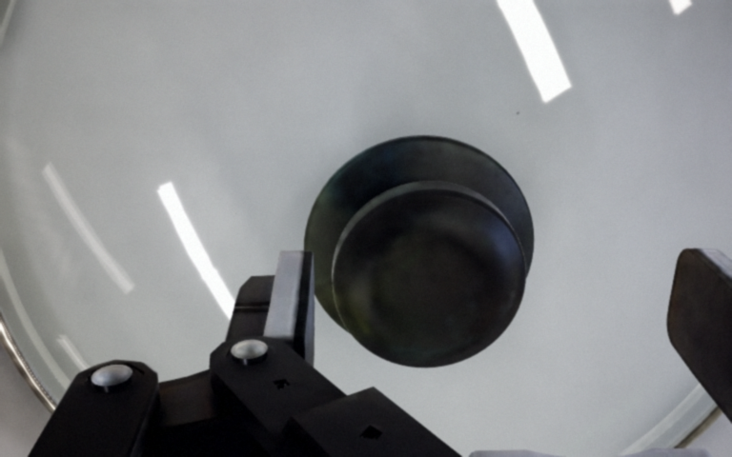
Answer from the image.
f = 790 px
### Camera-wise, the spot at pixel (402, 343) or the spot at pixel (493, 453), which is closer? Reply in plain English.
That's the spot at pixel (493, 453).

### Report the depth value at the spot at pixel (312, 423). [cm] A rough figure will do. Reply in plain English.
It's about 9cm away.

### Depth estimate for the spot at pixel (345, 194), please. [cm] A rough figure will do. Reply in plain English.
About 19cm.

